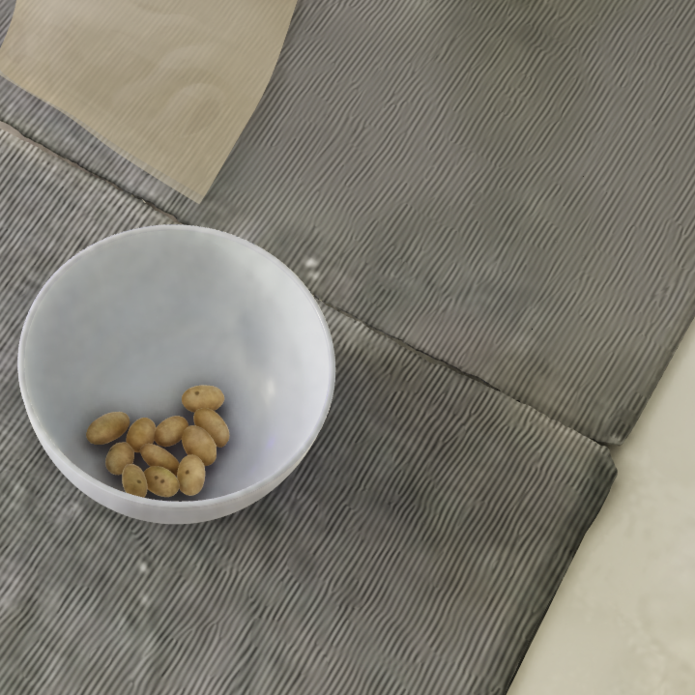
Give me the range from the camera to the point at (353, 564). 1.059 meters
Tell me the distance from the camera to the point at (516, 239). 1.158 meters
Could you tell me how far apart the point at (0, 219) and the point at (353, 564) really are? 0.262 meters
The point at (357, 501) is less than 2 meters from camera, true? Reply YES or NO. YES
Estimate depth: the point at (0, 219). 1.127 meters
